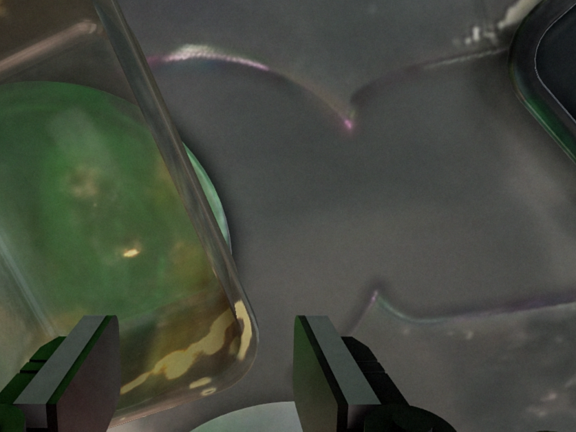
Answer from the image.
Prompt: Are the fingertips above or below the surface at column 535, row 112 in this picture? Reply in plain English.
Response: The fingertips appear below the surface at column 535, row 112 in the picture.

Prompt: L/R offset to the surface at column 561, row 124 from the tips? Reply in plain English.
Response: Should be 15.9 cm to the right.

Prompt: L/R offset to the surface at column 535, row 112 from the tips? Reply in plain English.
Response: Should be 14.7 cm to the right.

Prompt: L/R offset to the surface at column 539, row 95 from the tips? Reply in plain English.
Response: Should be 14.7 cm to the right.

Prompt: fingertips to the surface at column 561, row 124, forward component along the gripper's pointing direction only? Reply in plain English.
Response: 11.7 cm along the approach axis.

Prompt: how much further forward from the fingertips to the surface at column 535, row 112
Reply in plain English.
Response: I'd say 11.8 cm.

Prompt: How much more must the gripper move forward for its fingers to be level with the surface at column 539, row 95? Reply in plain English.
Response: It's 11.7 cm.

